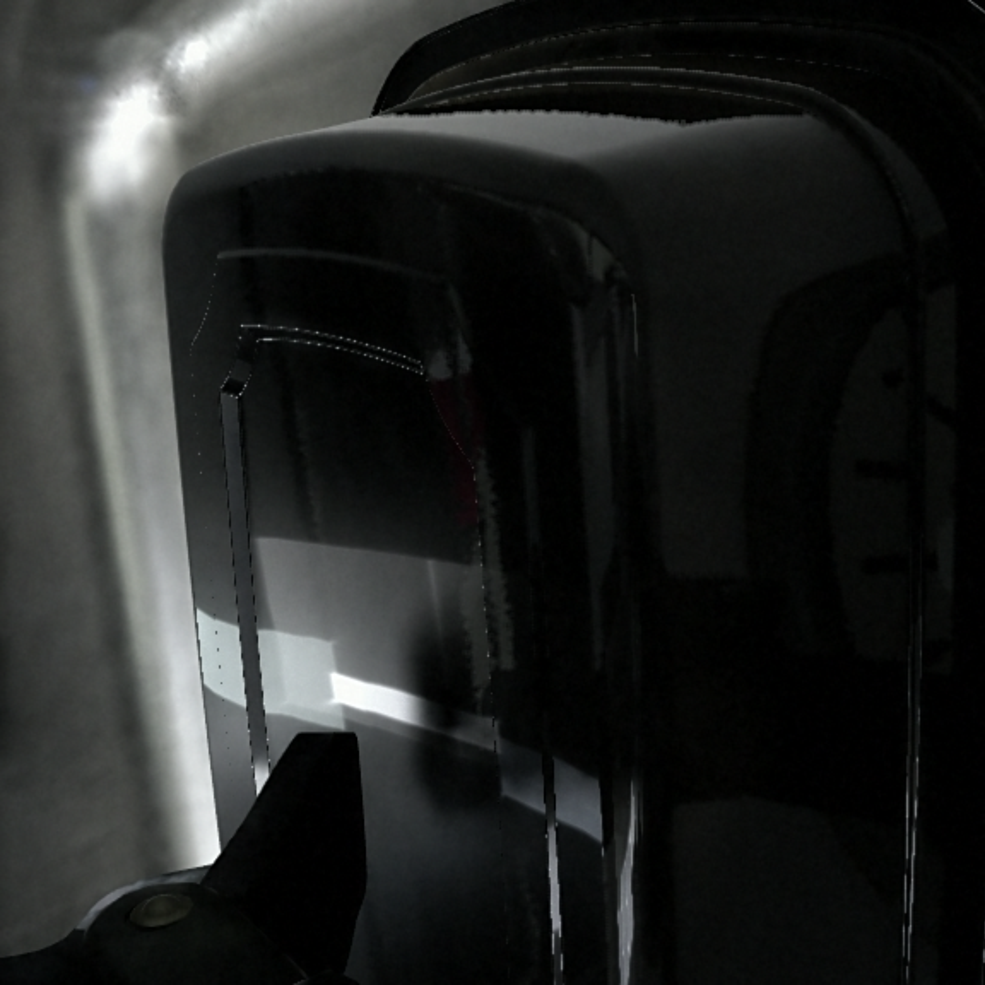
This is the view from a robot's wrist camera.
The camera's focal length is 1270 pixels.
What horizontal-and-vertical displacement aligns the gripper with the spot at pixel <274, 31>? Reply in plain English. Just 0.085 m left and 0.104 m up.
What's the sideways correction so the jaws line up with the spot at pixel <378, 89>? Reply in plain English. It comes to 0.059 m left.
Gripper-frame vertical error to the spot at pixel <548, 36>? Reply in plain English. About 0.096 m up.
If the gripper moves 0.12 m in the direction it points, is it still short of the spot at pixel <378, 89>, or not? No.
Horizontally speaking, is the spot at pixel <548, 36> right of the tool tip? No.
